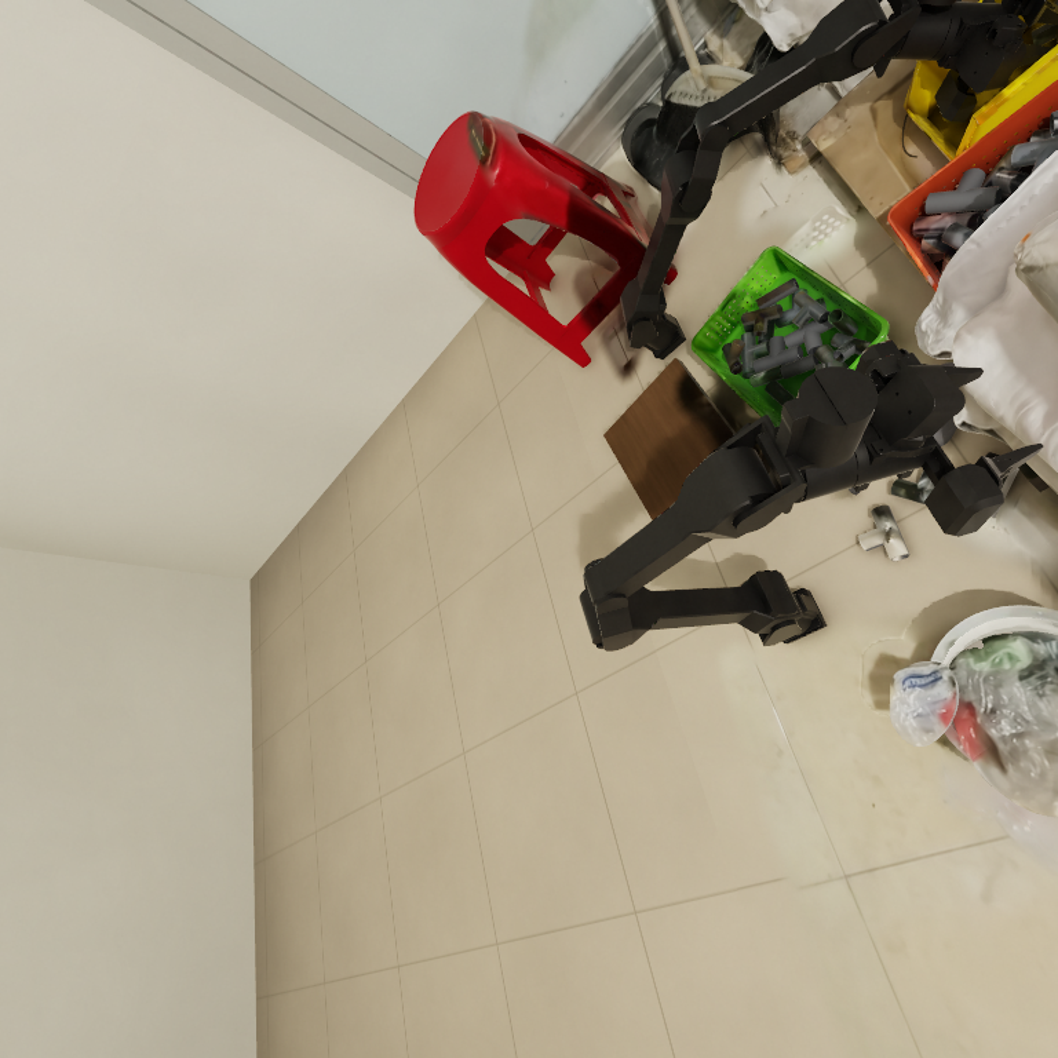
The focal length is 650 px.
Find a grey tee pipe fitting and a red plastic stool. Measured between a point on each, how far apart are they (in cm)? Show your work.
Grey tee pipe fitting: pixel (988, 199), depth ≈ 77.8 cm
Red plastic stool: pixel (475, 181), depth ≈ 109.1 cm
Difference across the image ≈ 66.7 cm
Depth difference = 109.1 − 77.8 = 31.3 cm
Distance = √(difference across the image² + depth difference²) = √(66.7² + 31.3²) = 73.7 cm
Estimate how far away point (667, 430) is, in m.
1.09
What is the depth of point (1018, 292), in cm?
63.1
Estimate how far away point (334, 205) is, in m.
1.49
